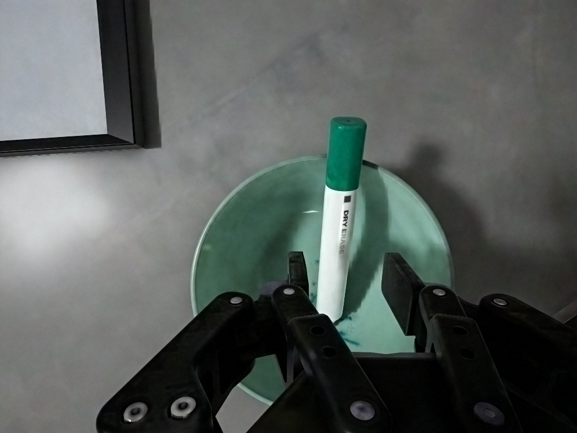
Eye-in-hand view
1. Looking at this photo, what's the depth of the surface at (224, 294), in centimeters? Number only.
11.9
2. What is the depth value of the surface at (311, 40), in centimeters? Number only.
26.3
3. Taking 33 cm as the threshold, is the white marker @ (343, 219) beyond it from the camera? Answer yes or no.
No
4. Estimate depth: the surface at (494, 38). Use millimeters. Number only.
266
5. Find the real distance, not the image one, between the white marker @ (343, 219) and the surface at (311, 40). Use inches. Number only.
6.1
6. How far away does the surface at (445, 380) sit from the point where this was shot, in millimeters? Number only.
81
